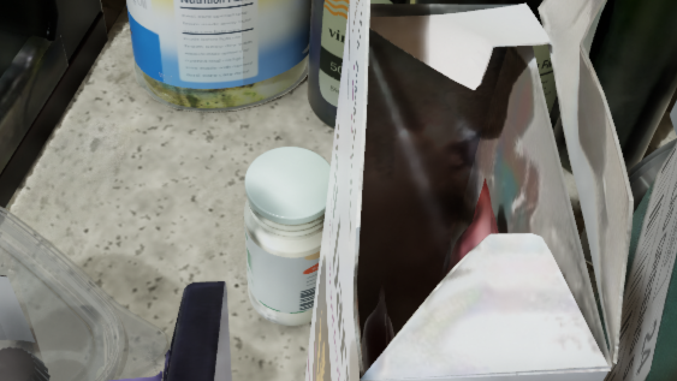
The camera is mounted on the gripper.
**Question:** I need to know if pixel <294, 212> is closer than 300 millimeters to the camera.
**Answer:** no

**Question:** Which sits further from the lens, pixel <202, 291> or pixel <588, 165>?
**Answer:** pixel <588, 165>

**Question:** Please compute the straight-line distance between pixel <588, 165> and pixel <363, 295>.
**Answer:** approximately 198 millimeters

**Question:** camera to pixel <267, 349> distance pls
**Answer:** approximately 510 millimeters

